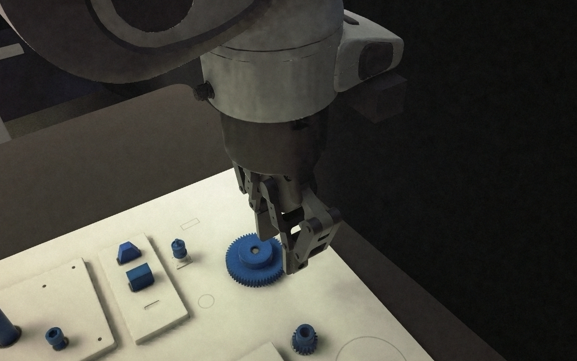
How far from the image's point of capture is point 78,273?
0.44 metres

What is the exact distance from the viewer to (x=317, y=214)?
0.31m

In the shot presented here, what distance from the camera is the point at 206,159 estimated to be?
1.944 ft

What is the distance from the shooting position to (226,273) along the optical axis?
451 mm

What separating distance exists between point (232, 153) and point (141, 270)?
18.3cm

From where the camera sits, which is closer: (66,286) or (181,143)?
(66,286)

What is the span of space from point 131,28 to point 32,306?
0.35m

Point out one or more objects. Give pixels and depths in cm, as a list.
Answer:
- small blue block [125,255]: 44.4 cm
- large blue gear [267,271]: 44.2 cm

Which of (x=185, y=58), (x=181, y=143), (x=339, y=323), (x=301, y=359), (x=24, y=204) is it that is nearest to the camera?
(x=185, y=58)

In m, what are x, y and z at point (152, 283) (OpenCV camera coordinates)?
(-0.131, 0.099, 0.431)

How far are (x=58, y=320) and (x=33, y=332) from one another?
0.02 meters

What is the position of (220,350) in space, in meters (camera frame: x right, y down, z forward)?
(-0.059, 0.148, 0.391)

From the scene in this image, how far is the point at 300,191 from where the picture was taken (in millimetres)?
313

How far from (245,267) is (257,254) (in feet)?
0.06

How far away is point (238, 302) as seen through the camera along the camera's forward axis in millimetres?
427

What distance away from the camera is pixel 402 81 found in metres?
0.30

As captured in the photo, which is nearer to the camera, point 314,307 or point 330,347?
point 330,347

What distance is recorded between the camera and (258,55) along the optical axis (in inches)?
9.34
